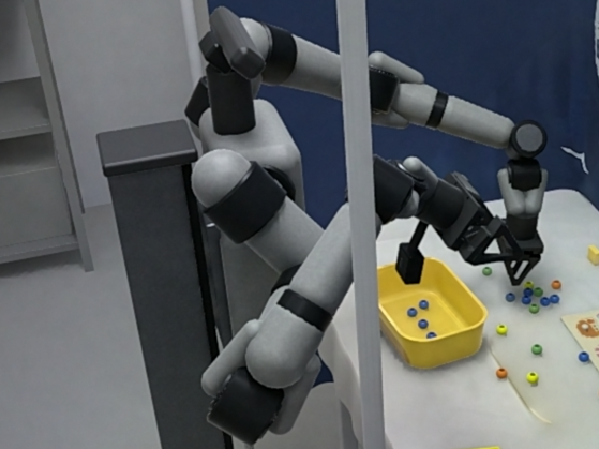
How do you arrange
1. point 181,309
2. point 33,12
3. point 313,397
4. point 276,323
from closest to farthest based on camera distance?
point 276,323 < point 181,309 < point 313,397 < point 33,12

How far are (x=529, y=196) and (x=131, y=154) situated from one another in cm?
72.2

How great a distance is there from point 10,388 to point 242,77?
186.1cm

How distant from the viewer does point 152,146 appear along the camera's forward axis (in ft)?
4.71

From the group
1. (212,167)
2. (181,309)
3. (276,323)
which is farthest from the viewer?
(181,309)

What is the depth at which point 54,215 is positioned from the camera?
3442 millimetres

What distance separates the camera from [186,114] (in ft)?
5.25

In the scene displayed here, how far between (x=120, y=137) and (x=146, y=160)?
0.08 metres

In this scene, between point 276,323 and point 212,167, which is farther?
point 212,167

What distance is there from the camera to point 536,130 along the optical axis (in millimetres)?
1757

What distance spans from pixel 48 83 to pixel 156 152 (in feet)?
6.05

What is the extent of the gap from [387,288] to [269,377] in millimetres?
797

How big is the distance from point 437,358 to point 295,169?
49.1cm

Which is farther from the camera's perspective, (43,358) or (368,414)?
(43,358)

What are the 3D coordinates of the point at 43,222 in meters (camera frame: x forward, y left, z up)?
(3.443, 0.825, 0.006)

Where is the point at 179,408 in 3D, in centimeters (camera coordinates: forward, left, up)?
(162.6, 18.5, -28.5)

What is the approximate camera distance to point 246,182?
1.32 metres

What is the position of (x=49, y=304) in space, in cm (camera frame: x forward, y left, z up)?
(333.9, 78.3, -25.3)

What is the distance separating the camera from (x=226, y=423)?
117.4 cm

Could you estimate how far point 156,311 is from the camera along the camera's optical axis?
1.53m

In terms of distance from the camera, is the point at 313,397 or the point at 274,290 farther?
the point at 313,397

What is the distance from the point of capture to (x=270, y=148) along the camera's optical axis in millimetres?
1411

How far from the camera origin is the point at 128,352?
309.3cm
